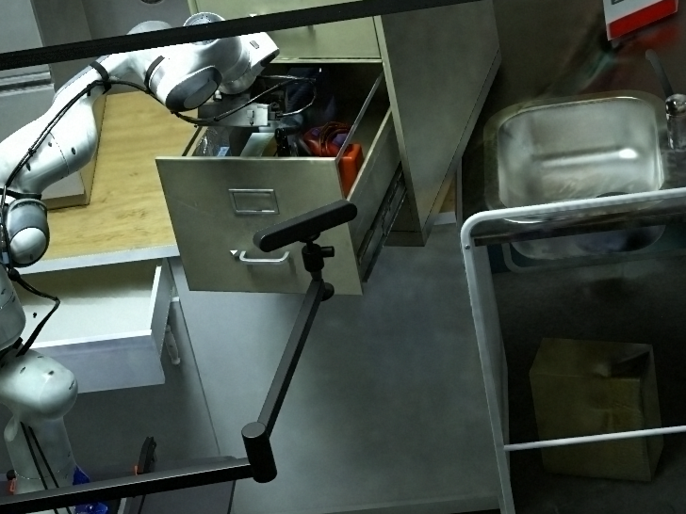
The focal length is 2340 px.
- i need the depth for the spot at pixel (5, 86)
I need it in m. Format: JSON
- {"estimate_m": 4.84}
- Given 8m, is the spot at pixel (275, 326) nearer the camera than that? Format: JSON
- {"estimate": true}
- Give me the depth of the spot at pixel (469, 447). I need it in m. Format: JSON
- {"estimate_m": 5.15}
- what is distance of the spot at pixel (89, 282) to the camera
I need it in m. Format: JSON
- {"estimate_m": 5.02}
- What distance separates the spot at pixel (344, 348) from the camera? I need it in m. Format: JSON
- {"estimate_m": 5.01}
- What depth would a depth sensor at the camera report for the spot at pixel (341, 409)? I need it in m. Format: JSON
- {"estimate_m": 5.10}
